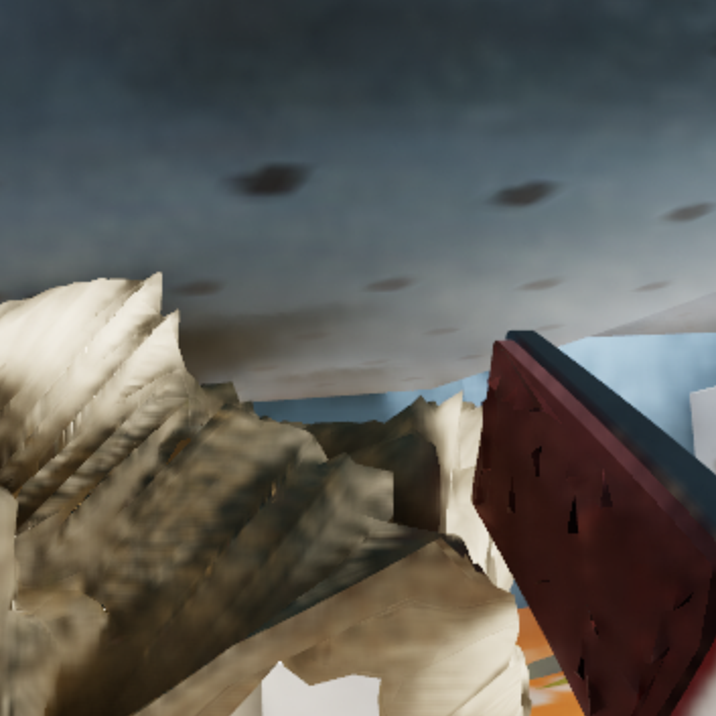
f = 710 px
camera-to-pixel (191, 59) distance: 0.04 meters
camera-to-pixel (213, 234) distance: 0.06 meters
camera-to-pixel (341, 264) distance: 0.08 meters
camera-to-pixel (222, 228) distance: 0.06 meters
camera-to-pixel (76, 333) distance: 0.07 meters
